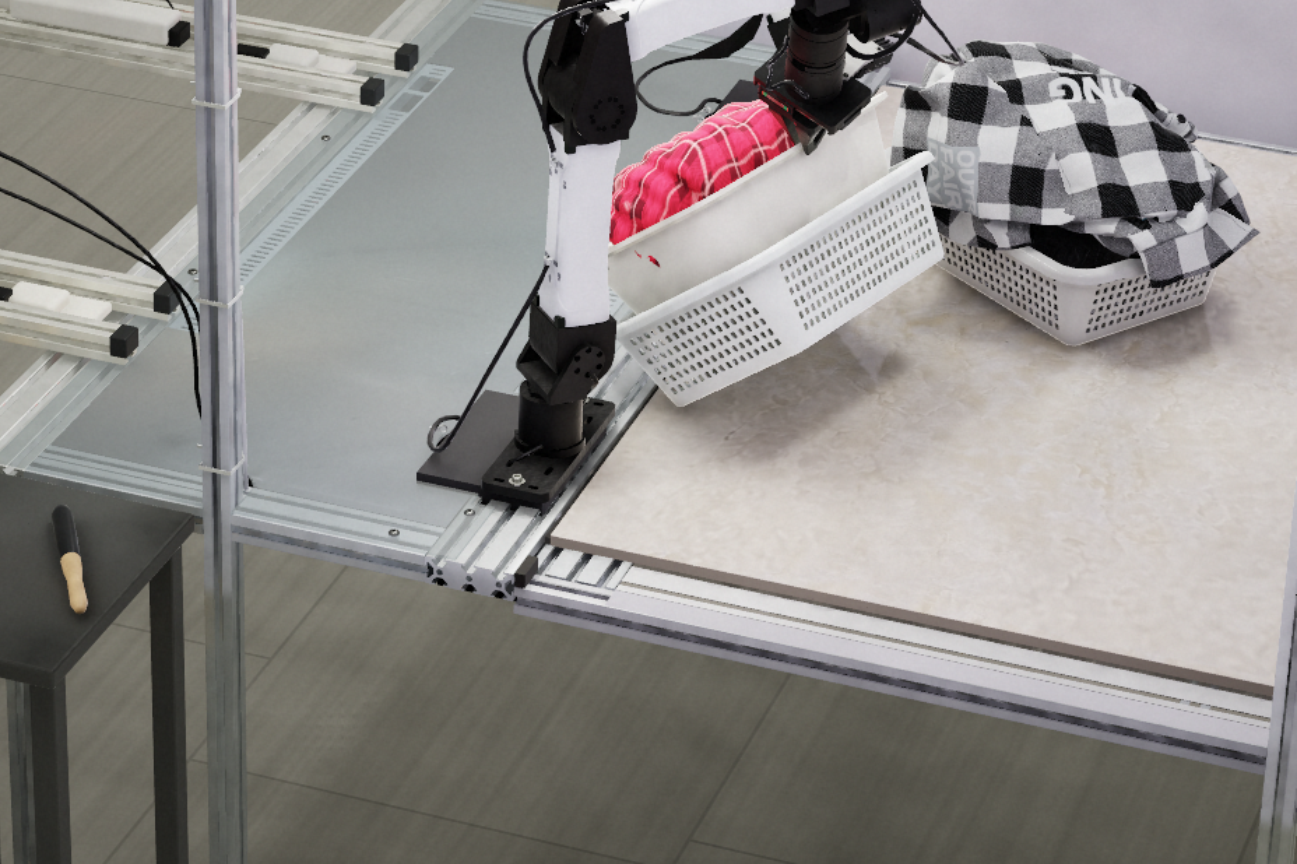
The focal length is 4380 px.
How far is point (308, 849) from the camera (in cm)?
500.3
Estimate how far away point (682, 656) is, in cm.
538.9
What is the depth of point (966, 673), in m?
3.985
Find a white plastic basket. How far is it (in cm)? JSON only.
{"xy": [1081, 325], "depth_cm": 450.8}
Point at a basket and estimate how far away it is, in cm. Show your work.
Position in the image: (733, 200)
Opposite edges: (628, 306), (885, 158)
Span in the image = sqrt((885 - 628)^2 + (306 - 158)^2) = 297 px
Real span ≈ 30.6 cm
Distance from the camera = focal length * real span / span in the image = 4380 * 30.6 / 297 = 451.3 cm
